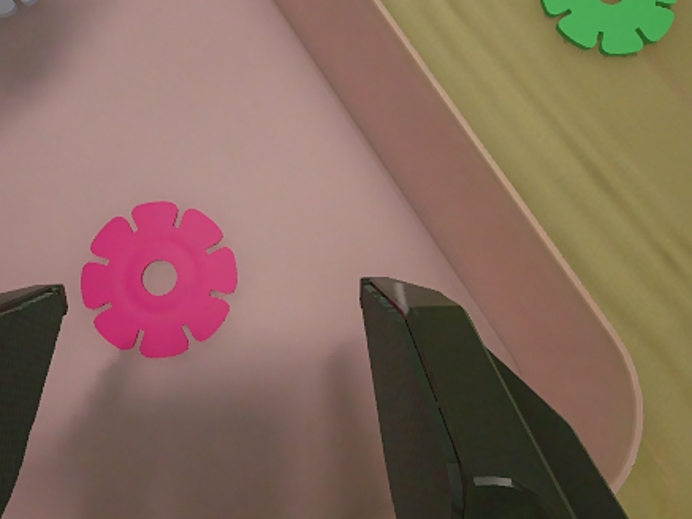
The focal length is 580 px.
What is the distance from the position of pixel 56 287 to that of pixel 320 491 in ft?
0.303

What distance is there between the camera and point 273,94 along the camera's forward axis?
166 millimetres

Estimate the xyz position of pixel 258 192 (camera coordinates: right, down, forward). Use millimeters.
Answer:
(-25, -19, 162)

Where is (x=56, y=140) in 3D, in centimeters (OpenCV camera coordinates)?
(-8.3, -3.4, 15.6)

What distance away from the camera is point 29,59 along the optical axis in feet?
0.515

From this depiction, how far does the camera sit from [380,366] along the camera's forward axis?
86mm

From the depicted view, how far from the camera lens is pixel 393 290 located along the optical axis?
0.284ft

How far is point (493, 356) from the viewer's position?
76 millimetres

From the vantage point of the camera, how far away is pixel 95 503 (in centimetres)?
14.9

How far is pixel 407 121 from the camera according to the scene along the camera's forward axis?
145mm

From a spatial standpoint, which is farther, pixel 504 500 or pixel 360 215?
pixel 360 215

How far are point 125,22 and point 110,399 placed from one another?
10.8cm

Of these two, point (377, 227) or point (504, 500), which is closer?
point (504, 500)

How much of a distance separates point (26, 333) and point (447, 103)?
9.5 cm

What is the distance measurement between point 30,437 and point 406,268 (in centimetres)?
10.8

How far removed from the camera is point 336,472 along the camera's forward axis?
0.158 meters

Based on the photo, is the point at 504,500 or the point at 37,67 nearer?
the point at 504,500
